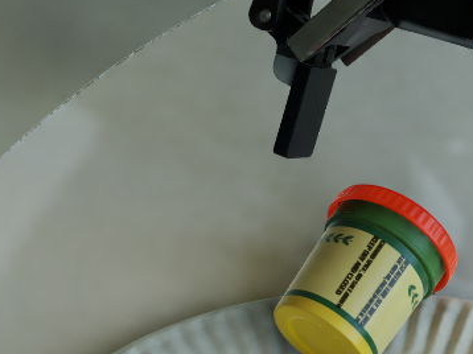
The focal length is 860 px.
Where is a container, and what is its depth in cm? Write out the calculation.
Position in the image: (373, 271)
Edge pixels: (311, 253), (402, 323)
Apparent size = √((402 − 311)² + (323 − 253)²) = 115 px
Actual size ≈ 4.0 cm
Distance from the camera = focal length × actual size ÷ apparent size = 860 × 4.0 ÷ 115 = 29.9 cm
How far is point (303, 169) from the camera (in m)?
0.393
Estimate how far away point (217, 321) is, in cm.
32.9
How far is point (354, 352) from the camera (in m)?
0.286
